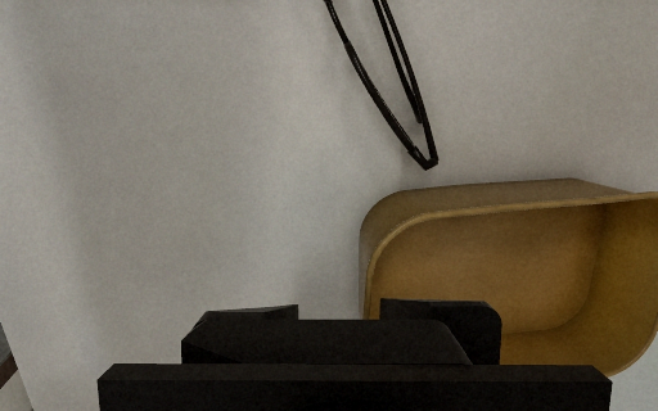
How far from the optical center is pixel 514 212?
0.21 metres

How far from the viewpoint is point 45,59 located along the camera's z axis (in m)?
0.16

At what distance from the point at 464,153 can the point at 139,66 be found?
0.17 meters

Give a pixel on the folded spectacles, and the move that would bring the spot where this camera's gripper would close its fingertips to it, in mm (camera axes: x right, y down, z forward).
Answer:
[406, 141], offset (29, -81, -19)

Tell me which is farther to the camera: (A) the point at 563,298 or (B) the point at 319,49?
(A) the point at 563,298

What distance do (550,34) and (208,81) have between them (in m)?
0.17

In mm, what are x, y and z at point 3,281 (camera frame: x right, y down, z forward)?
(-166, 39, 187)

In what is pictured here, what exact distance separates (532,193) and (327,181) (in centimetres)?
10.6

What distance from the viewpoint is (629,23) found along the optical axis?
19.4 cm

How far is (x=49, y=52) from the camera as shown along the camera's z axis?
0.518ft

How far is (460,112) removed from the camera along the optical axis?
0.20m

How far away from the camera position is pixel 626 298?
0.22 metres

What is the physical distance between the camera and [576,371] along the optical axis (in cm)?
7.6

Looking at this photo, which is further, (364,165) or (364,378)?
(364,165)

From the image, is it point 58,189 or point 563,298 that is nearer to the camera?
point 58,189

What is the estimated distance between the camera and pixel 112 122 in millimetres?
171

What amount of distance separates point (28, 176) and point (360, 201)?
0.16 m

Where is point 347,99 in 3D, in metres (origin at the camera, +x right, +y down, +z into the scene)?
(0.009, -0.053, 0.184)
